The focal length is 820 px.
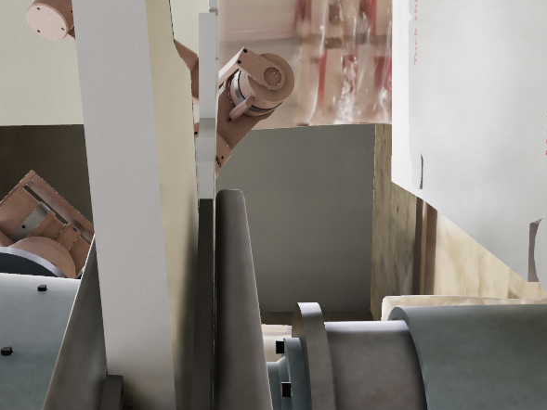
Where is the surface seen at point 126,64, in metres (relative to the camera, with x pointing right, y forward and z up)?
(-0.015, 0.082, 0.014)

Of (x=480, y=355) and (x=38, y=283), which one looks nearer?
(x=480, y=355)

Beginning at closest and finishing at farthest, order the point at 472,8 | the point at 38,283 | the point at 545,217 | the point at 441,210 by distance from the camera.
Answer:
the point at 545,217 < the point at 472,8 < the point at 38,283 < the point at 441,210

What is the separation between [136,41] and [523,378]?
1.613 ft

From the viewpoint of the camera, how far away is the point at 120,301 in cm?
8.9

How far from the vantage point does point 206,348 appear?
96mm

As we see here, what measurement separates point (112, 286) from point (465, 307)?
0.529 meters

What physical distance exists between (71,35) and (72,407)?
3.346ft

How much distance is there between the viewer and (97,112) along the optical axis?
84 mm

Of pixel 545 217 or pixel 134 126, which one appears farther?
pixel 545 217

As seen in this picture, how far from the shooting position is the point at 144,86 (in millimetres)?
83

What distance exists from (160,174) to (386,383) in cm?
46.7

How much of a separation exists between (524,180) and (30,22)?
76.4cm

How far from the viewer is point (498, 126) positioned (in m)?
0.527

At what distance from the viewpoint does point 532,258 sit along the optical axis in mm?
484

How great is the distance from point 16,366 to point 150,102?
0.443 metres

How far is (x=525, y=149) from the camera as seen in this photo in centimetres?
48.2

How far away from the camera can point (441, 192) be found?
0.673 m

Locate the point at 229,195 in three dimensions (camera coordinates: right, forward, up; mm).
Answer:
(-6, 120, 1)

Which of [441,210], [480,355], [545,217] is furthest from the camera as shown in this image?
[441,210]

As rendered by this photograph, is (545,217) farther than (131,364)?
Yes

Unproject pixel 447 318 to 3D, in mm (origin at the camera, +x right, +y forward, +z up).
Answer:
(118, 567, -77)

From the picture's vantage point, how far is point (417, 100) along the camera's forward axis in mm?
741
